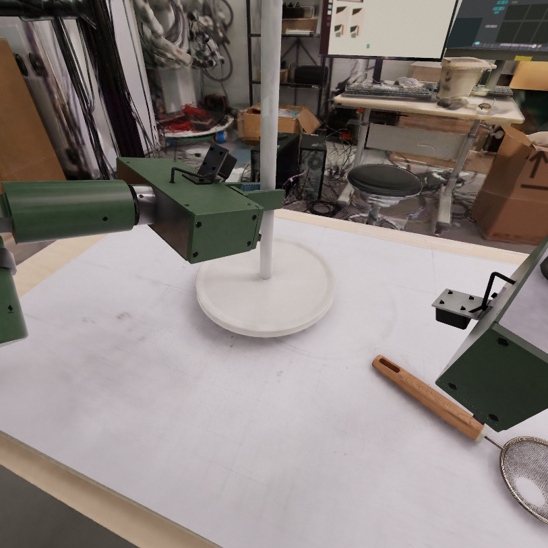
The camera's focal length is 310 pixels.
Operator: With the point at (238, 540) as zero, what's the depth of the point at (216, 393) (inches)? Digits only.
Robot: 3.7
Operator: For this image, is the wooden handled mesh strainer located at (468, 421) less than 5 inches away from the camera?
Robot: No.
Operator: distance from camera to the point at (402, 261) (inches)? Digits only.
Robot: 21.2
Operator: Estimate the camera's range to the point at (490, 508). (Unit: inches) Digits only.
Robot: 11.1
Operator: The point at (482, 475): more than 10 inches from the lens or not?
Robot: Yes.
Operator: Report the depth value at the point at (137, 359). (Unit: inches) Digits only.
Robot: 15.2
